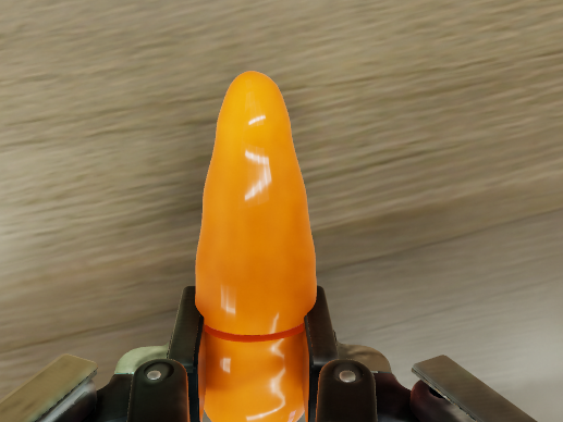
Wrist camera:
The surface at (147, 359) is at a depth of 137mm.
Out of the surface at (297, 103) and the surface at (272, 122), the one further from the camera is the surface at (297, 103).
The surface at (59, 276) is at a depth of 218mm.
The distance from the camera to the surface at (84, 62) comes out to 189mm.
